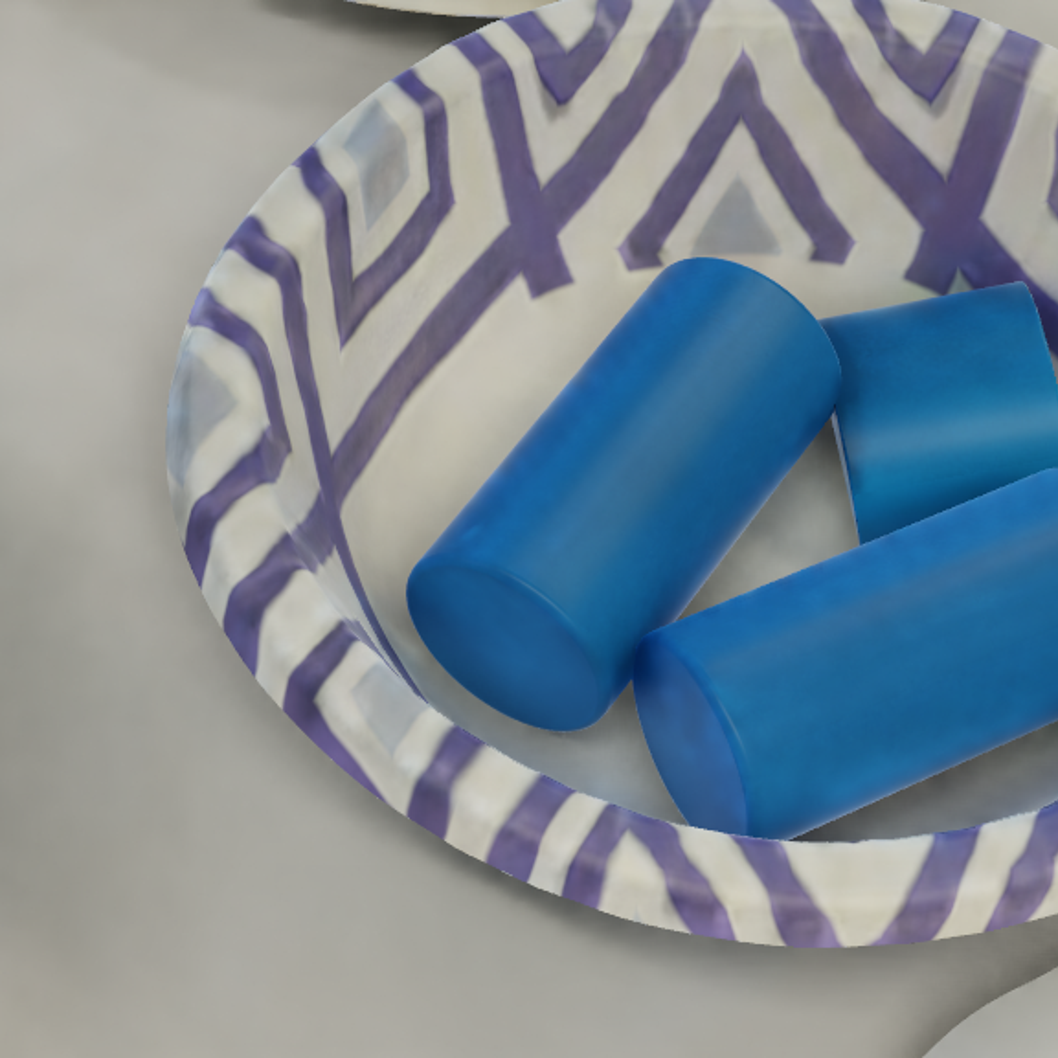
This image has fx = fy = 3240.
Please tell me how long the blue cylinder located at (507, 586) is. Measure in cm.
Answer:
6.5 cm
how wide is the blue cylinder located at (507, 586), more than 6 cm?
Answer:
no
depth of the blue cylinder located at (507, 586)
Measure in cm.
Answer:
38.6 cm
